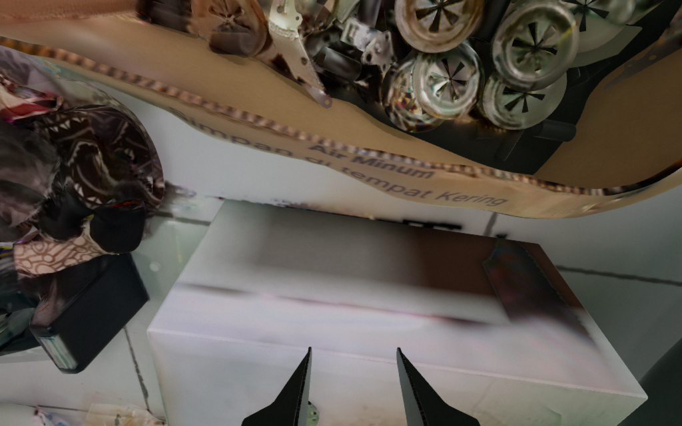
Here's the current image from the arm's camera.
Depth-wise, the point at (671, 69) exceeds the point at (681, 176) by 1 inch.
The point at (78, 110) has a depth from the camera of 8 inches.
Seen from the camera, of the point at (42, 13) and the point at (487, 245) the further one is the point at (487, 245).
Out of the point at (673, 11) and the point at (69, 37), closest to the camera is the point at (69, 37).
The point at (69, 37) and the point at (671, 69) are 10 inches apart.
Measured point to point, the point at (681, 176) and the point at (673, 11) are 3 inches apart.
